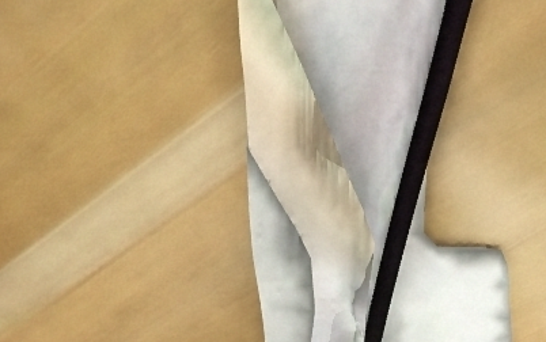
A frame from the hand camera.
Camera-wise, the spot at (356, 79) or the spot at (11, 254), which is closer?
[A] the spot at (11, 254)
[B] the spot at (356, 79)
[B] the spot at (356, 79)
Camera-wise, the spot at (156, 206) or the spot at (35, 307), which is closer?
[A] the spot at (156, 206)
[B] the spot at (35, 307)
[A] the spot at (156, 206)
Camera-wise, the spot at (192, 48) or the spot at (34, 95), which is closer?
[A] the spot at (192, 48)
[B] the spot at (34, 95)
[A] the spot at (192, 48)
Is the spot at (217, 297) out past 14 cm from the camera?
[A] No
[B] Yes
[B] Yes
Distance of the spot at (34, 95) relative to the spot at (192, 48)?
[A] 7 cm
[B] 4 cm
[A] 7 cm
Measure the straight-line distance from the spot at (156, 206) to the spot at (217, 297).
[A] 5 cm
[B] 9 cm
[A] 5 cm
